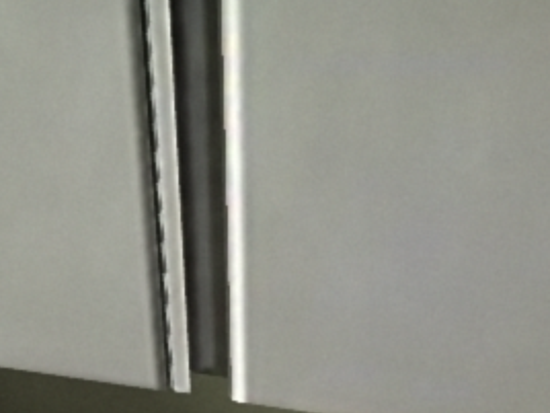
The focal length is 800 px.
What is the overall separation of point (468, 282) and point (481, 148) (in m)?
0.06

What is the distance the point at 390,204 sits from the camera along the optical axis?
30.6 centimetres

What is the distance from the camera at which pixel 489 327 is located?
0.32 meters

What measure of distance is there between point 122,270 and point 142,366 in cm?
5.1

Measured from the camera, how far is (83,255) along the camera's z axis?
0.35 metres

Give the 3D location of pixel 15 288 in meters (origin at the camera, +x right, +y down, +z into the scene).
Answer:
(-0.118, 0.037, 0.367)

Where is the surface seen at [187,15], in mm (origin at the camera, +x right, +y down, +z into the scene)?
(-33, -74, 311)

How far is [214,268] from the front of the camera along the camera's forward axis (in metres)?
0.36

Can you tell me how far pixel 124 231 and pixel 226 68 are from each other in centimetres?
8.7

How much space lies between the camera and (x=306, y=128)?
0.30 metres

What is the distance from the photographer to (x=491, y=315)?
316mm

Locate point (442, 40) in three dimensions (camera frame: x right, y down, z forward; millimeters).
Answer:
(58, -58, 276)

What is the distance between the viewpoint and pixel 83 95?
0.32m

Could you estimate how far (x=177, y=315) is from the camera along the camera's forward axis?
1.159 ft

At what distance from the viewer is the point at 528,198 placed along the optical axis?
29.2 centimetres

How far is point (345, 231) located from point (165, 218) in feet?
0.25
